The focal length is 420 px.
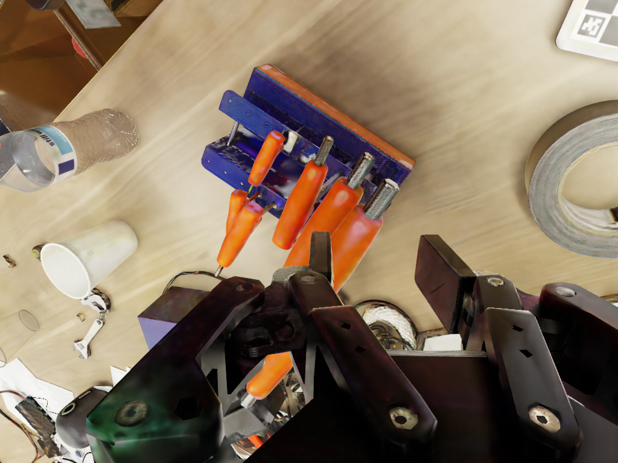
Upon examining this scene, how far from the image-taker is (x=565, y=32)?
337mm

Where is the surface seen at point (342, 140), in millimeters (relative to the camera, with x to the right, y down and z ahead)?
(34, -92, 429)

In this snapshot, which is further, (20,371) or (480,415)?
(20,371)

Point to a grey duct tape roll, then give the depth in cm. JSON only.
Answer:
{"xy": [586, 236], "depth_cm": 37.0}

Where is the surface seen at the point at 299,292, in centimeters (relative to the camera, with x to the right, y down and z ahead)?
(-0.3, 1.7, 11.7)

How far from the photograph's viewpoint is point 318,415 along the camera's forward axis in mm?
82

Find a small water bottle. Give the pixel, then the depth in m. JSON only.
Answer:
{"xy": [102, 135], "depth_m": 0.509}

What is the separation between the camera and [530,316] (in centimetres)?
10.2

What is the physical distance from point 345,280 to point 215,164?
0.250 metres

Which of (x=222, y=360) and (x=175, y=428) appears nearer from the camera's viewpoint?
(x=175, y=428)

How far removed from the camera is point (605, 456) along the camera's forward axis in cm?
7.5

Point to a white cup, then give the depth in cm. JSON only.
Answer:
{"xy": [67, 260], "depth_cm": 62.5}

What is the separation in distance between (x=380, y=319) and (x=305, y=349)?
1.399 ft

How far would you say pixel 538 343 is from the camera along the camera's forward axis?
0.092 m

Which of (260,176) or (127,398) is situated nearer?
(127,398)

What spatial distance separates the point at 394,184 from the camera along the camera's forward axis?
22.2 cm

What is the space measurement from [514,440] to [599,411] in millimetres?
57

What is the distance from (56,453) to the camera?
112.3 centimetres

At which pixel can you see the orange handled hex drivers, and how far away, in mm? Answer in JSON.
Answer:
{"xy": [346, 254], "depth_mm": 237}

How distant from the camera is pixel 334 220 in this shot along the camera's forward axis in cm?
25.9

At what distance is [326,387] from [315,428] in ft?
0.036
